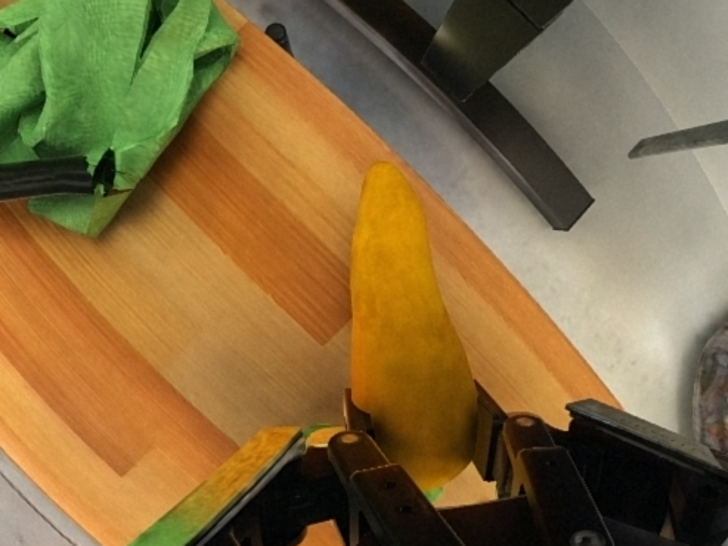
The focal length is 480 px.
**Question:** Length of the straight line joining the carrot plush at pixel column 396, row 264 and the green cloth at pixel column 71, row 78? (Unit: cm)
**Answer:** ~13.2 centimeters

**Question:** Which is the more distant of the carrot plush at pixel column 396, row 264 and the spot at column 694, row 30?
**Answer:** the spot at column 694, row 30

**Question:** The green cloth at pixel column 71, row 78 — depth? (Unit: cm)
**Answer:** ~13.9 centimeters

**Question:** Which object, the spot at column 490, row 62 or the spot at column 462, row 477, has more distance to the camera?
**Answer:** the spot at column 490, row 62

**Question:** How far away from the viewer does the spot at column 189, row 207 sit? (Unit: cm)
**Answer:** ~18.3 centimeters

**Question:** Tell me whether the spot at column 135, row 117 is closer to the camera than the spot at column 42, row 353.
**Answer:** yes

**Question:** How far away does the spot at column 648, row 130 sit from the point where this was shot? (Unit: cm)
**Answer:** ~76.5 centimeters

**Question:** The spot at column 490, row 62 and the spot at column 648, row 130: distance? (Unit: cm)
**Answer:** ~46.8 centimeters

